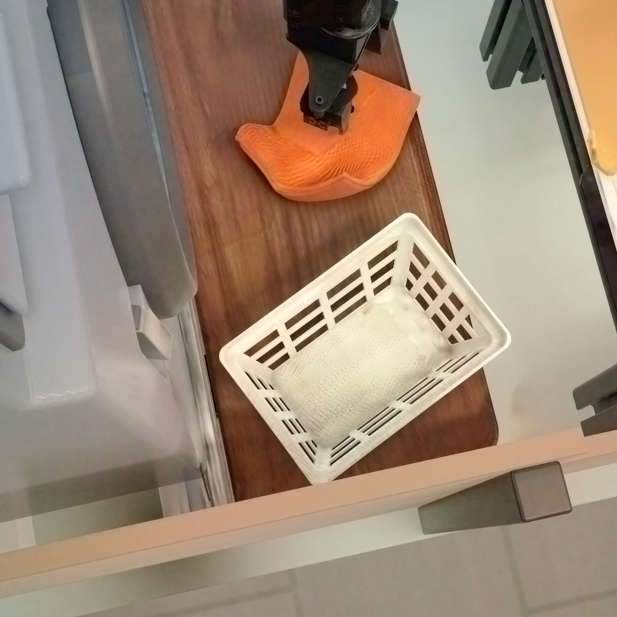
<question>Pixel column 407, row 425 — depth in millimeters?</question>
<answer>Looks like 684 mm.</answer>
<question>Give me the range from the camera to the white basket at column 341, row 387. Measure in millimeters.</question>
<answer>Maybe 688 mm.</answer>
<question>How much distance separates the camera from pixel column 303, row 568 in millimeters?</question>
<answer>Looks like 1509 mm.</answer>
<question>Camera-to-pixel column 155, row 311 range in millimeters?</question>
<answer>Pixel column 155, row 311 sits about 476 mm away.</answer>
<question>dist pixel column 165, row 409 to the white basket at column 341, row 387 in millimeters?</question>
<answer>Roughly 229 mm.</answer>
